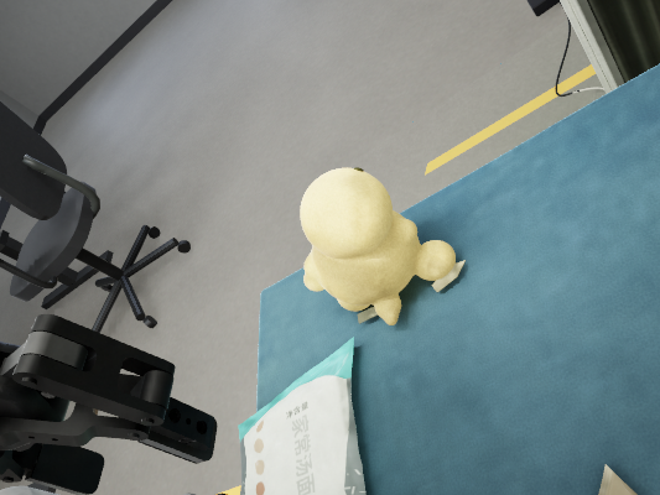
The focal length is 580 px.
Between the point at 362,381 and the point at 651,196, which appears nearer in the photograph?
the point at 651,196

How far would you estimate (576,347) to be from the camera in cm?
49.4

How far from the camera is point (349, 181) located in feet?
1.836

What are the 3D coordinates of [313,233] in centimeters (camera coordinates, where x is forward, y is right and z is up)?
(57.0, -1.6, 1.4)

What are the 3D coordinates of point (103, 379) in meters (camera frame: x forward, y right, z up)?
(0.222, -0.086, -0.050)

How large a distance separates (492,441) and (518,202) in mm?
251

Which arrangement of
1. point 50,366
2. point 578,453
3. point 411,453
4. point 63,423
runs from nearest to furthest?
point 50,366 < point 63,423 < point 578,453 < point 411,453

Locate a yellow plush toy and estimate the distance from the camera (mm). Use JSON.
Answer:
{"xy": [385, 254], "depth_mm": 582}

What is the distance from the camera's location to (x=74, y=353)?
0.718ft

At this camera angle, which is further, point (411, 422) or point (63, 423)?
point (411, 422)

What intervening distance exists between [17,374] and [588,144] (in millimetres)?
560

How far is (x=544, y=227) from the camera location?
57.7 cm

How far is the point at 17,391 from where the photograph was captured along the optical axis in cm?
22.5

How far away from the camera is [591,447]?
0.447m

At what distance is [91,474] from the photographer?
323 millimetres

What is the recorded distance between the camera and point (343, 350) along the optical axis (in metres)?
0.647

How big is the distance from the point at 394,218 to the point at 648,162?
244 mm

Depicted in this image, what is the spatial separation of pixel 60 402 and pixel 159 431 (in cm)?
4.3
